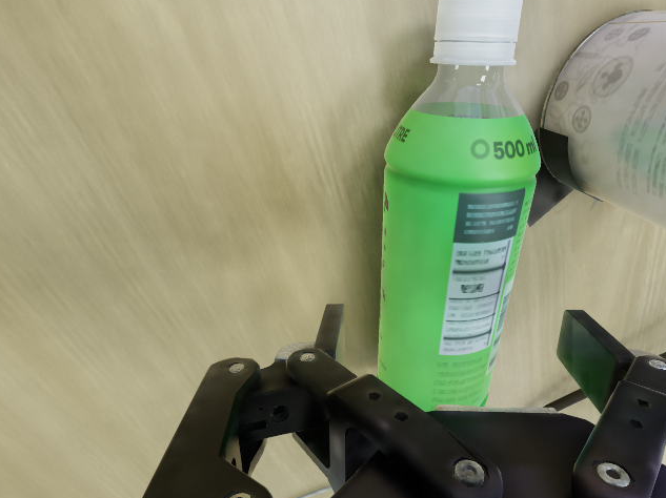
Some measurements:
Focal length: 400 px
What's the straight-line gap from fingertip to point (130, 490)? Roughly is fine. 26 centimetres.
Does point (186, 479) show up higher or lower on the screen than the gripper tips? Lower.
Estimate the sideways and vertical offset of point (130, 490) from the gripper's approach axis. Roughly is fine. Left: 20 centimetres; down: 16 centimetres.
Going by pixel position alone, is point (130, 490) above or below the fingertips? Below.
